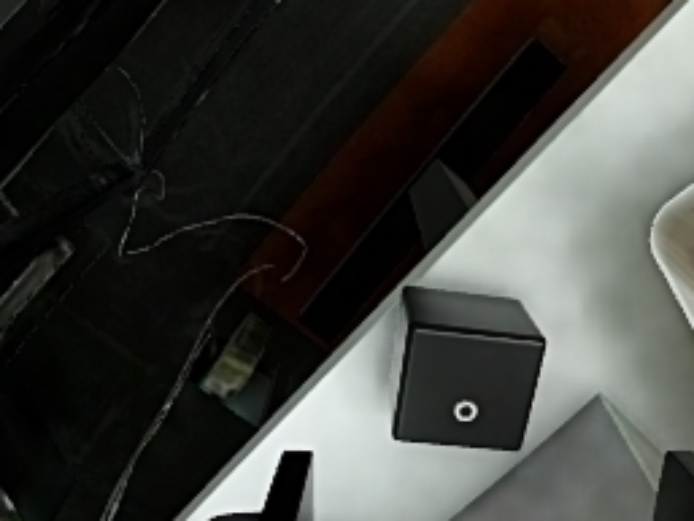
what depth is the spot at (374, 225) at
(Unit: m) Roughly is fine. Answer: 1.08 m
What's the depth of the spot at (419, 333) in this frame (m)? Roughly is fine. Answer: 0.35 m
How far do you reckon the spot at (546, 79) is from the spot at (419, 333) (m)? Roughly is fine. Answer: 0.76 m
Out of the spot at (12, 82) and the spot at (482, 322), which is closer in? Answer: the spot at (12, 82)
